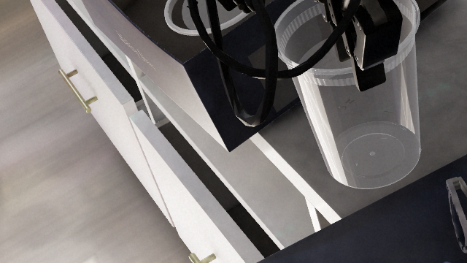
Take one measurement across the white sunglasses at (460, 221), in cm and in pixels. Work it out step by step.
Physical size ≈ 5.6 cm
Endpoints: (455, 176), (464, 252)
Size in the image = √((464 - 455)² + (252 - 176)²) = 77 px
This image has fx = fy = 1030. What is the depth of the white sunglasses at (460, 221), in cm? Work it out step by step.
Distance from the camera = focal length × physical size / size in the image = 1030 × 5.6 / 77 = 74.9 cm
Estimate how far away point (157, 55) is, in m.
0.933
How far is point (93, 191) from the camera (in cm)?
190.0
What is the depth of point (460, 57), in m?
0.967
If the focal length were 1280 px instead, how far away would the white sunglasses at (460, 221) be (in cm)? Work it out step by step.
Distance from the camera = focal length × physical size / size in the image = 1280 × 5.6 / 77 = 93.1 cm
